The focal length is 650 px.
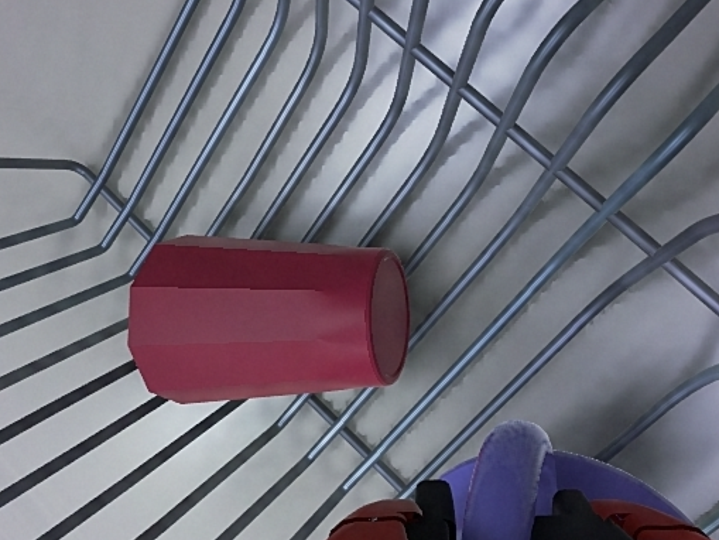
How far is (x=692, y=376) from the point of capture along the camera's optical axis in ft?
0.446

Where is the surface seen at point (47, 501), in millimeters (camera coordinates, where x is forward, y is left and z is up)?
(248, 116, -86)

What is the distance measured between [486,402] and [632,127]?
0.074 metres

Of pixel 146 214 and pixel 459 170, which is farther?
pixel 146 214

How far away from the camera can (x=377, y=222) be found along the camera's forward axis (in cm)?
16.0

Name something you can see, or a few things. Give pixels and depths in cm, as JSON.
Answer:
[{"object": "metal dish rack", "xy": [582, 10], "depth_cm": 10.4}, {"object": "red cup", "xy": [283, 328], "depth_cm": 13.7}]

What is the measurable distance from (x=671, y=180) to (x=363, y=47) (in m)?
0.072

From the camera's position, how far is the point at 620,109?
13.5 centimetres

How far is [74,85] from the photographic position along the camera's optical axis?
0.655 ft

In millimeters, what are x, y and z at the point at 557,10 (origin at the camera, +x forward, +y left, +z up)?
(137, -42, 55)

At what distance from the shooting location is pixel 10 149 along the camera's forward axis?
21.7cm

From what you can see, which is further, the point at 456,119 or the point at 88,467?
the point at 88,467

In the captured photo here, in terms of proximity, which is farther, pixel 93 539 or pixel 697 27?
pixel 93 539

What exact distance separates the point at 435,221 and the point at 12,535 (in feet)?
0.719

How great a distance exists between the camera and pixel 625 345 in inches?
5.71

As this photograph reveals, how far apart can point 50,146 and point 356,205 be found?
0.107 m

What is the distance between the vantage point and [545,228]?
0.484 ft

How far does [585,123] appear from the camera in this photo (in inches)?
4.27
